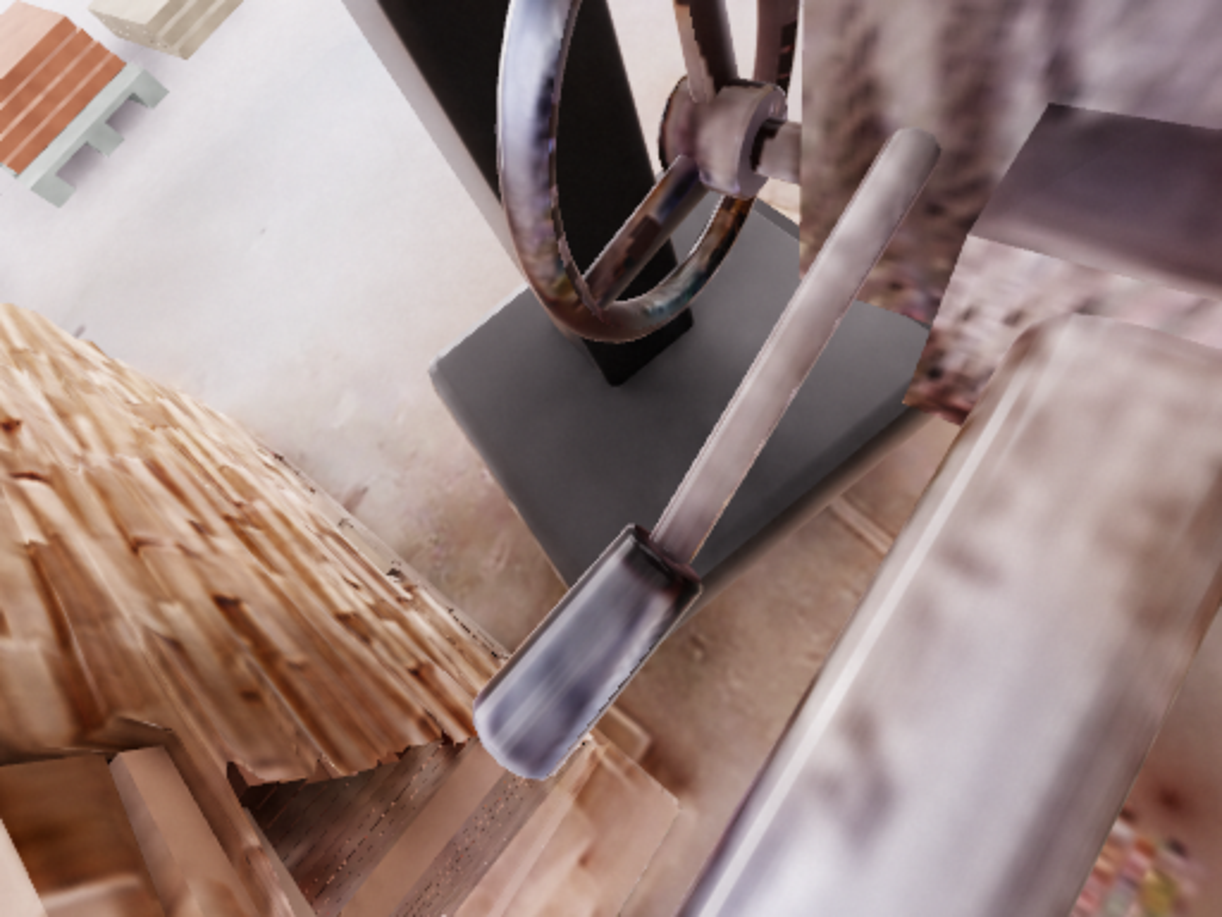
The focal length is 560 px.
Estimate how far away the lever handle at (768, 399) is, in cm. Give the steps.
True size: about 14.5 cm
Edge pixels: (500, 763), (918, 197)
Size in the image = sqrt((918 - 500)^2 + (763 - 197)^2) = 704 px
Depth = focal length * true size / size in the image = 560 * 14.5 / 704 = 11.5 cm
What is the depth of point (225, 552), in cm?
51.6
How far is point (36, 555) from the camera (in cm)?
36.9
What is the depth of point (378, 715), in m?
0.422
